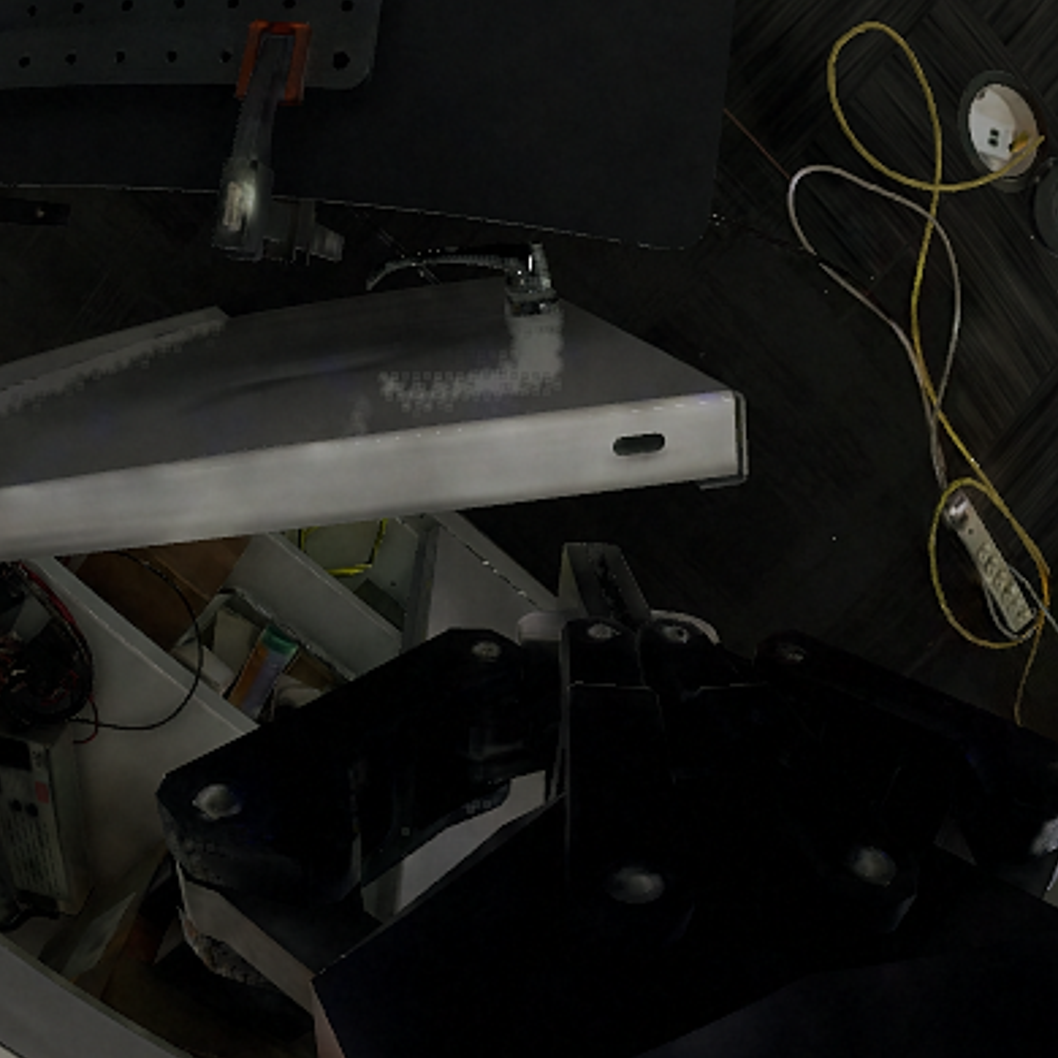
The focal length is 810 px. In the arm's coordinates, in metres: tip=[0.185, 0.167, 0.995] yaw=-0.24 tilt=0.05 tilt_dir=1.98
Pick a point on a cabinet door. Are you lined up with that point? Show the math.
Cabinet door: at (66, 486)
Where the gripper would land: (483, 297)
Gap right in the picture ≈ -0.133 m
Gap up in the picture ≈ 0.004 m
Picture right, in the arm's axes = (cos(yaw), sin(yaw)) = (cos(-0.24), sin(-0.24)) = (0.971, -0.238)
Picture up, in the arm's axes = (-sin(yaw), cos(yaw)) = (0.238, 0.971)
Move = gap right × picture right + gap up × picture up = -0.133 × (0.971, -0.238) + 0.004 × (0.238, 0.971) = (-0.128, 0.036) m
Goal = tip + move = (0.185, 0.167) + (-0.128, 0.036) = (0.057, 0.203) m
Distance to move = √((-0.128)² + 0.036²) = 0.133 m
Lined up (within 0.02 m)? 0.133 ≥ 0.02, so no
